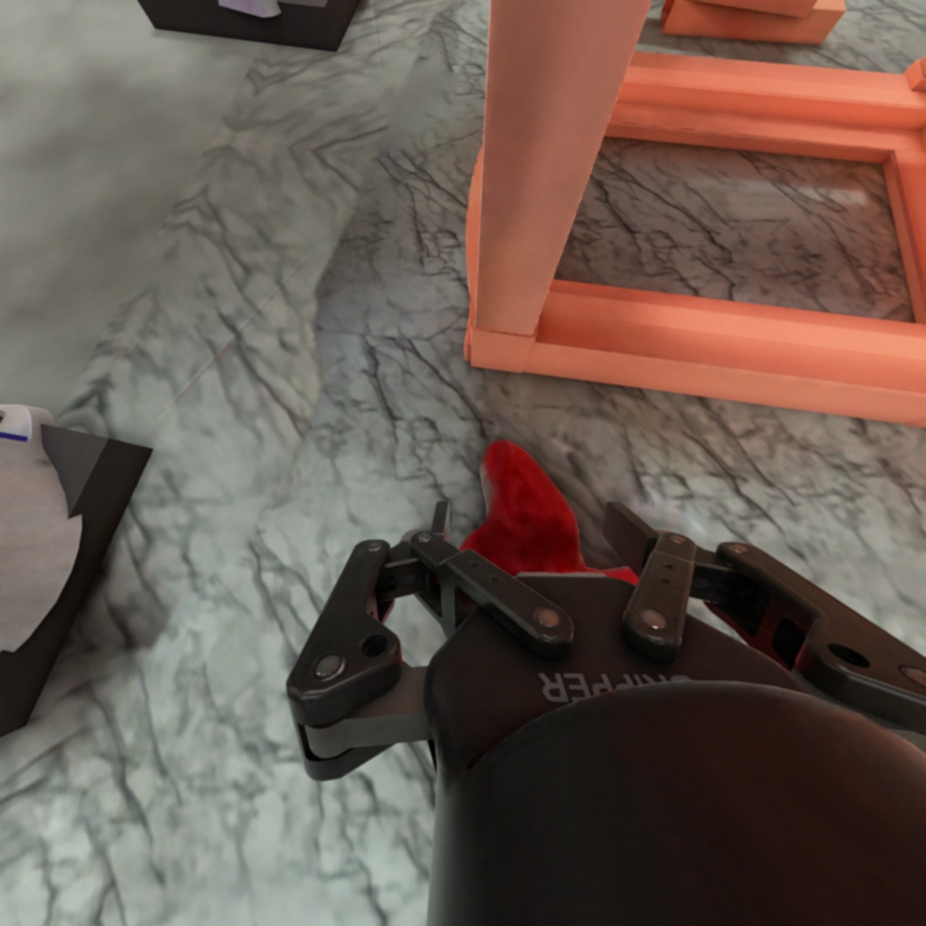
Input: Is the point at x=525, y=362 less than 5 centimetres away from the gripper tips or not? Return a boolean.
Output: False
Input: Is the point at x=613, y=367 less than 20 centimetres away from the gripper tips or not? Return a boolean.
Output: True
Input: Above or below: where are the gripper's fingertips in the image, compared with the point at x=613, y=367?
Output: Below
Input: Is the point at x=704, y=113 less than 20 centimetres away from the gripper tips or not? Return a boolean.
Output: False
